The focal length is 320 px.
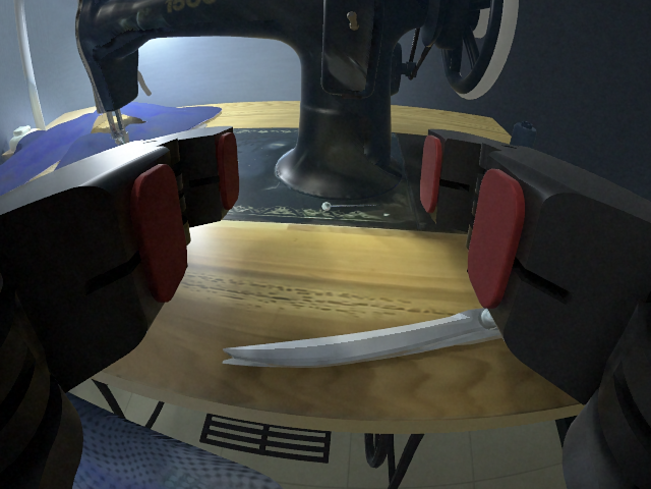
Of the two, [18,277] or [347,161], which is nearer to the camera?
[18,277]

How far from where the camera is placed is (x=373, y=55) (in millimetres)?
180

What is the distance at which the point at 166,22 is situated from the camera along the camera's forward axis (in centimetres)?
18.7

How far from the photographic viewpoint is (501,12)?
0.430 feet

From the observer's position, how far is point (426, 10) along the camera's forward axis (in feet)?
0.571

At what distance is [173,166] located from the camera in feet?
0.370

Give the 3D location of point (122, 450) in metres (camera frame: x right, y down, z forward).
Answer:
(-0.180, 0.183, 0.206)

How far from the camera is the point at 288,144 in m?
0.318

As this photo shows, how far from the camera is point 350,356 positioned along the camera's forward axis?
13.2 centimetres

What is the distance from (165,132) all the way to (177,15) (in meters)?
0.195

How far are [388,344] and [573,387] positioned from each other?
0.289ft

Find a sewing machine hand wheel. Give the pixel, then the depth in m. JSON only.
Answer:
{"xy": [447, 16], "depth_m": 0.167}

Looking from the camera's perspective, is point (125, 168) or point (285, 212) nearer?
point (125, 168)

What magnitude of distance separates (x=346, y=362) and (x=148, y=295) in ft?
0.291

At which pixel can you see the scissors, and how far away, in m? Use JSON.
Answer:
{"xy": [340, 350], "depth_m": 0.134}

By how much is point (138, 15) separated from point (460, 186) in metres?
0.263

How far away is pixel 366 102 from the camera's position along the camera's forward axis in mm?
214

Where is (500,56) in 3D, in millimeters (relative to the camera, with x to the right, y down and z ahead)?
(104, -111, 150)

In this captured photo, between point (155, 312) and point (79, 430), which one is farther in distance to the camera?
point (155, 312)
